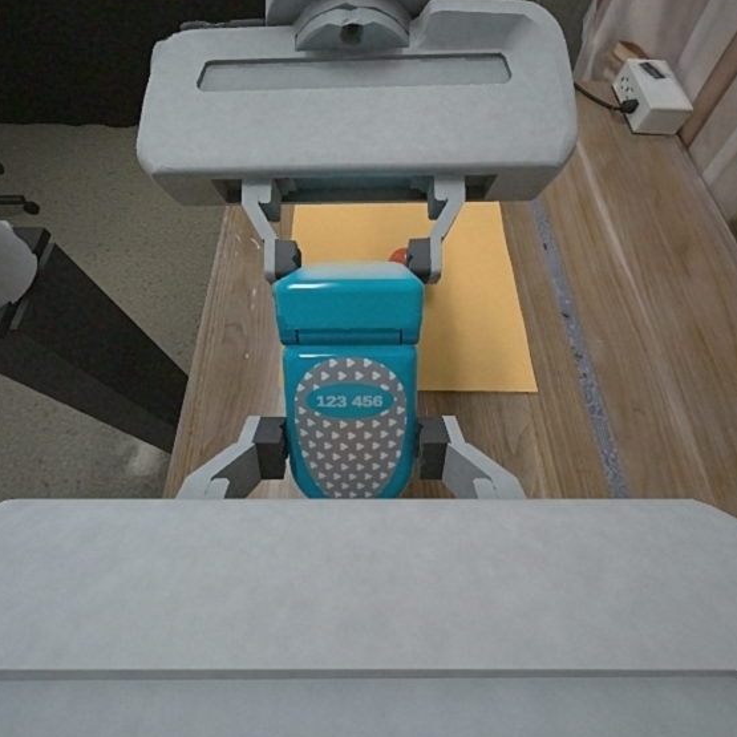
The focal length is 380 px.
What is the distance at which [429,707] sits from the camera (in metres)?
0.069

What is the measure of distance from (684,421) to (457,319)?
274 mm

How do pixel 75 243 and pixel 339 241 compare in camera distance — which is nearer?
pixel 339 241

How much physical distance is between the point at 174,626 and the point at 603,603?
85 millimetres

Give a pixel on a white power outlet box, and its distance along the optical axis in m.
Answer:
(657, 101), 0.611 m

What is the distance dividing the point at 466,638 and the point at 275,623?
36 mm

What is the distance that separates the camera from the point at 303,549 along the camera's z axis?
8.9 centimetres

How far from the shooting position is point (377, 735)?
0.066 metres

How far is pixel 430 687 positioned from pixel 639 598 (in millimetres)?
47

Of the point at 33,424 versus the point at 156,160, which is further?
the point at 33,424

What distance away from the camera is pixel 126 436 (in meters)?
1.270

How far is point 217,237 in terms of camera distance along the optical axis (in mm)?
1618

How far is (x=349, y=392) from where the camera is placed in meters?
0.135

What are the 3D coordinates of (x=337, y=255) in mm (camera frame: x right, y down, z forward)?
(-43, -158, 521)

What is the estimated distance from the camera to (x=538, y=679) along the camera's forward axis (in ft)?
0.240

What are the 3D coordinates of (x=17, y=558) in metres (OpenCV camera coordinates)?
(-0.078, 0.042, 0.085)

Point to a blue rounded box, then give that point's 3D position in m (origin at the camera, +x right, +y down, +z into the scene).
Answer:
[327,405], at (-0.015, 0.012, 0.136)

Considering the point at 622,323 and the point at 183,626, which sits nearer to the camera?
the point at 183,626

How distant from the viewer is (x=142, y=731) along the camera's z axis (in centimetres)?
6.4
